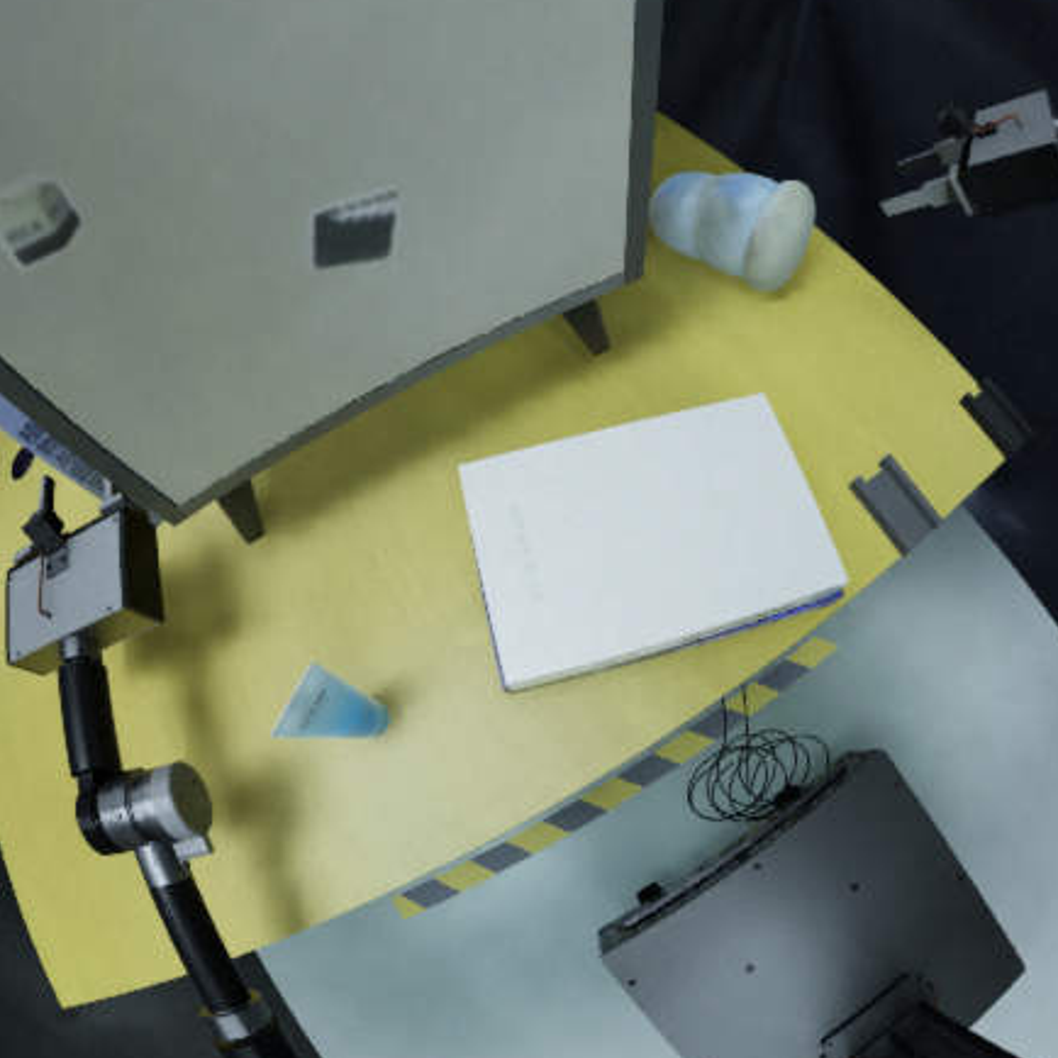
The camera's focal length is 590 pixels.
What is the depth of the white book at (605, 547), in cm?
42.6
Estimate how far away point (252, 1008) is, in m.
0.236
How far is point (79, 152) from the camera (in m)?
0.144
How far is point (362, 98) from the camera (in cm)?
20.9
